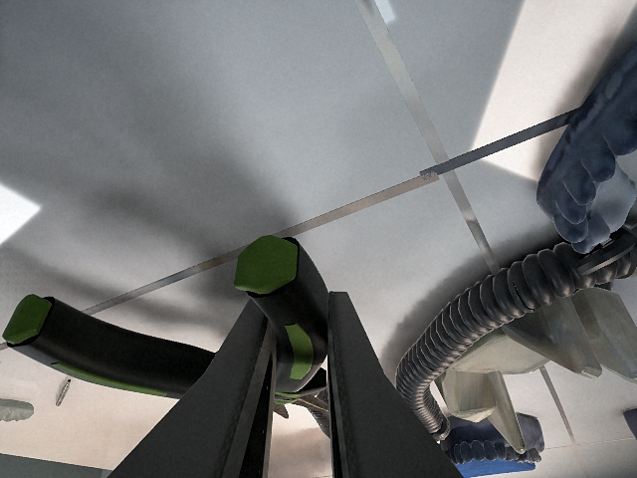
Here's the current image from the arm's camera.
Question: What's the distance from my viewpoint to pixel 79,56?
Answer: around 73 millimeters

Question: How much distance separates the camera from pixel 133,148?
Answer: around 90 millimeters

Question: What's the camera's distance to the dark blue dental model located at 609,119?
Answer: around 79 millimeters

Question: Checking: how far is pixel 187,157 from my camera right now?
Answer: around 92 millimeters

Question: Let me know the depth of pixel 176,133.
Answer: around 87 millimeters

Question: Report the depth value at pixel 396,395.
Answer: around 72 millimeters

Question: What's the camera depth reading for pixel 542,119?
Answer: around 87 millimeters

